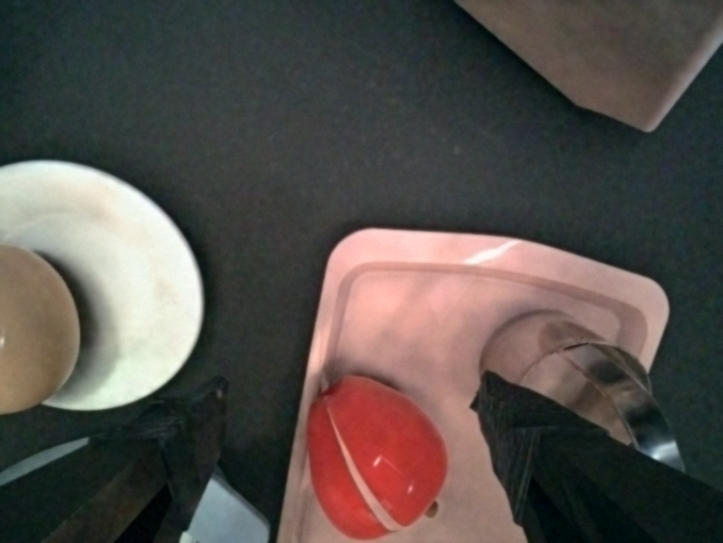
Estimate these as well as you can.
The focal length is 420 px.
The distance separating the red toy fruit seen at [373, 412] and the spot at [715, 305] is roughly 17.0 cm.
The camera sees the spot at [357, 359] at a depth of 18.5 cm.
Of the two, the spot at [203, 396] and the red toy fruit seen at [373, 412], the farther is the red toy fruit seen at [373, 412].
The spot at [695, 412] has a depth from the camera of 20.9 cm.
